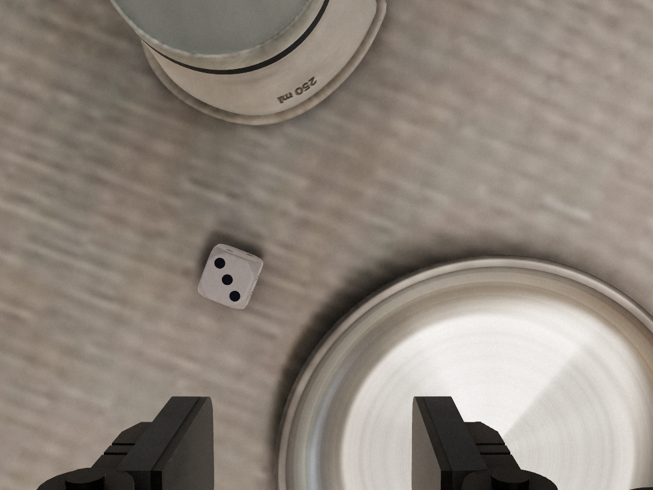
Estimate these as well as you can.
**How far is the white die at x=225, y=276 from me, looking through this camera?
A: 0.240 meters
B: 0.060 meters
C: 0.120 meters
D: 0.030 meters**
A

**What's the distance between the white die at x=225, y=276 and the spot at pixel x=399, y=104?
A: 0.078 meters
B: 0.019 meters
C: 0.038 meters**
A

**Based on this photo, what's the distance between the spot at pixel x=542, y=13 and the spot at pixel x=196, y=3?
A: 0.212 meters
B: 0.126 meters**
B

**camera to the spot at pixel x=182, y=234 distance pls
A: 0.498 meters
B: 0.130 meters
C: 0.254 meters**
C

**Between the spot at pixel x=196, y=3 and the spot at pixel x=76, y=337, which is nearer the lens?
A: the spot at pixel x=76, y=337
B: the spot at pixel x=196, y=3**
B

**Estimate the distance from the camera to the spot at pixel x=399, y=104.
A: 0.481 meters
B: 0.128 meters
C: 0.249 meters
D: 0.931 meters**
C

